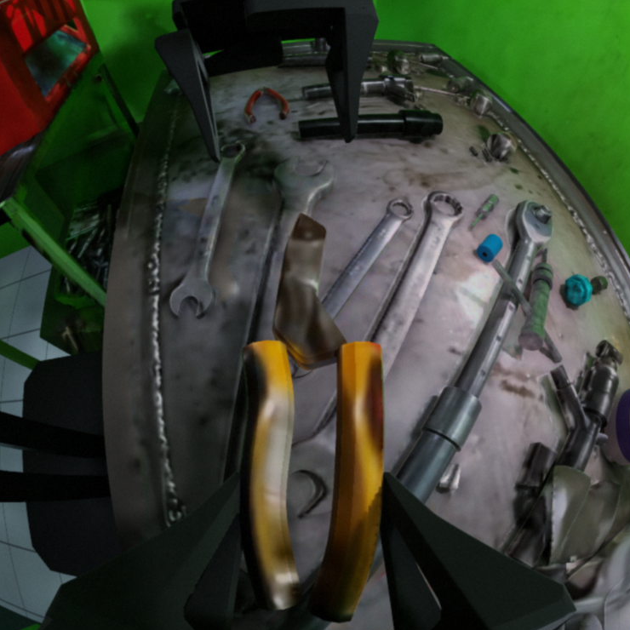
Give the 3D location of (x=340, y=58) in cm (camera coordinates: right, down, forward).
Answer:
(1.6, -16.0, 15.6)

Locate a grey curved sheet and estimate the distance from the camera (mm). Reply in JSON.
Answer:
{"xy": [581, 512], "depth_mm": 141}

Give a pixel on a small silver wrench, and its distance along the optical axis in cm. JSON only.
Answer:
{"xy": [199, 258], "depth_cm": 23.9}

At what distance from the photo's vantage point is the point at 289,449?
0.103 m

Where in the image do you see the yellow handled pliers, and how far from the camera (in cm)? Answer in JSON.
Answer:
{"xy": [260, 483], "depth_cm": 9.2}

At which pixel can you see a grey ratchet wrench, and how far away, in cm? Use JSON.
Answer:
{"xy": [436, 445], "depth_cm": 16.3}

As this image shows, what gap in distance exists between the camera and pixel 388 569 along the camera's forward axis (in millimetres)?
79

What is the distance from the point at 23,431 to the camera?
0.356 m

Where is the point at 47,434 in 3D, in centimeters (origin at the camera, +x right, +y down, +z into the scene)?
(-48.8, 21.6, 41.6)

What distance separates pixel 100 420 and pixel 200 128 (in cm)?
76.5

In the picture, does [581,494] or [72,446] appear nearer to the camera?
[581,494]

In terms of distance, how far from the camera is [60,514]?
522 millimetres

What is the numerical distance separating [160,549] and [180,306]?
193mm

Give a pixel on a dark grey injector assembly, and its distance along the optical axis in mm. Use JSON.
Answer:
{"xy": [598, 386], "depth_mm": 171}

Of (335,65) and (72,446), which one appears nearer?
(335,65)

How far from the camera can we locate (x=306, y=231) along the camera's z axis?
0.462 feet

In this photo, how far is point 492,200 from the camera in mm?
266

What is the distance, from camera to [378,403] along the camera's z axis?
0.104 metres

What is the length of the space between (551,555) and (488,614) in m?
0.180

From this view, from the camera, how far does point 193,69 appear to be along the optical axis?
12.4cm

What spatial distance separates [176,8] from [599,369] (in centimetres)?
36.7

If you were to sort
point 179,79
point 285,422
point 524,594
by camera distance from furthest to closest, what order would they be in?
point 179,79, point 285,422, point 524,594
